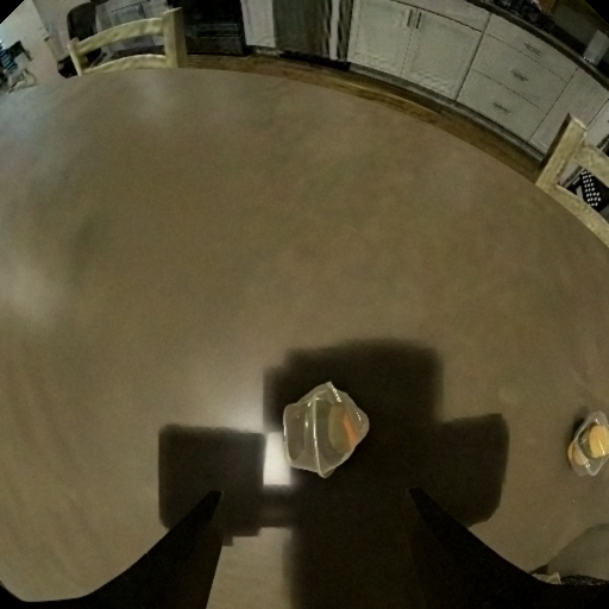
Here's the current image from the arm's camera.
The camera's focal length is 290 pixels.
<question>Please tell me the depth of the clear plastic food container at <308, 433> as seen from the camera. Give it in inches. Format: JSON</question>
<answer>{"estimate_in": 4.1}</answer>
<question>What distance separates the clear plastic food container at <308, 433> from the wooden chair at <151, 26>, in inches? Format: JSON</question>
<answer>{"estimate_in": 29.6}</answer>
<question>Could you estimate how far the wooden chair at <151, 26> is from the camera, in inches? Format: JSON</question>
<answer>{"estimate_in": 13.1}</answer>
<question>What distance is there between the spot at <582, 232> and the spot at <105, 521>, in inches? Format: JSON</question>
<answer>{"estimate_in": 18.2}</answer>
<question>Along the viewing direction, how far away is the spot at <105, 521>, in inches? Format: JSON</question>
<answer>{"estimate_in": 4.4}</answer>
